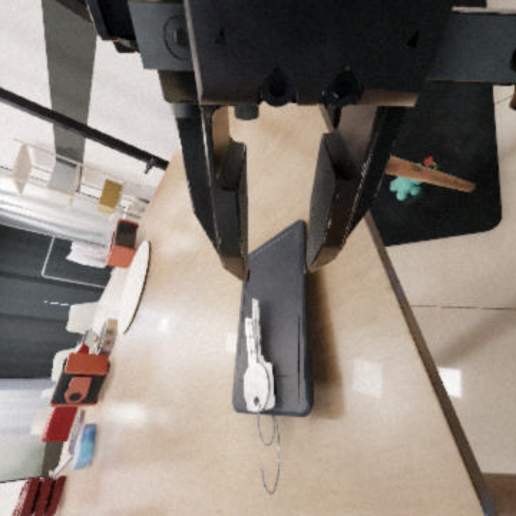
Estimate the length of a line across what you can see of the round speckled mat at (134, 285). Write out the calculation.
Physical size ≈ 19.2 cm
Edge pixels: (123, 333), (146, 240)
Apparent size = √((146 − 123)² + (333 − 240)²) = 96 px
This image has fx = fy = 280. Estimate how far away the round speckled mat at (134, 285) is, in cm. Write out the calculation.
Depth = focal length × physical size / apparent size = 280 × 19.2 / 96 = 56.0 cm
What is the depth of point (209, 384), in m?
0.22
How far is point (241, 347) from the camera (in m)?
0.18
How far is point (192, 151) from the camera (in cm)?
7.1
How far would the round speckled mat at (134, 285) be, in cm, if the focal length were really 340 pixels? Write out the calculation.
Depth = focal length × physical size / apparent size = 340 × 19.2 / 96 = 68.0 cm
